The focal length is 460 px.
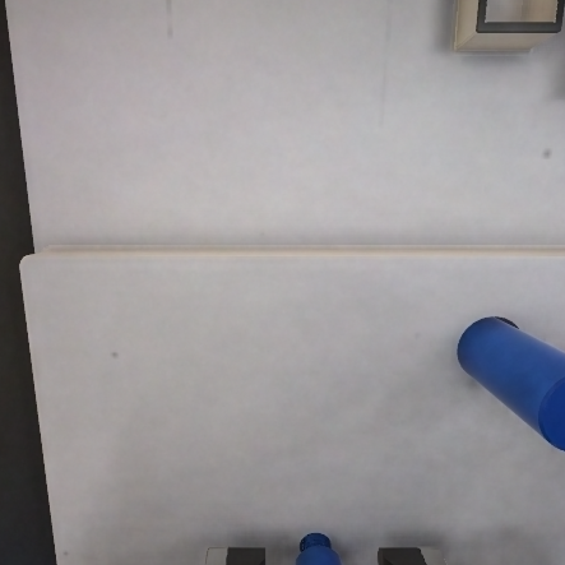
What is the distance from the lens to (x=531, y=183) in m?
0.126

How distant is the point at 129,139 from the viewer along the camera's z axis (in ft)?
0.400

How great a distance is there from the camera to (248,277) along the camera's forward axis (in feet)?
0.376

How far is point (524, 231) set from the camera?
0.128 metres

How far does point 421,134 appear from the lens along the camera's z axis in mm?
124

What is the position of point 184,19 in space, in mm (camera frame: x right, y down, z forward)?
(-24, -64, 118)

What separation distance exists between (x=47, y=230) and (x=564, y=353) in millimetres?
126

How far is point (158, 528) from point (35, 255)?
0.266 ft

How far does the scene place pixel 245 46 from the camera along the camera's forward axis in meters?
0.119

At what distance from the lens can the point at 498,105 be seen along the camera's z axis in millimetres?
123

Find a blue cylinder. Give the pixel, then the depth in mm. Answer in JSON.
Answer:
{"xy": [524, 369], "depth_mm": 92}

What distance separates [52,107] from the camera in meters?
0.120

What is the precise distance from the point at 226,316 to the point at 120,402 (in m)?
0.037

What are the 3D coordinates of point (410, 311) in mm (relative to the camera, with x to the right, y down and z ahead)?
(32, 8, 117)

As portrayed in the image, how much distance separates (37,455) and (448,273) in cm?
13.5
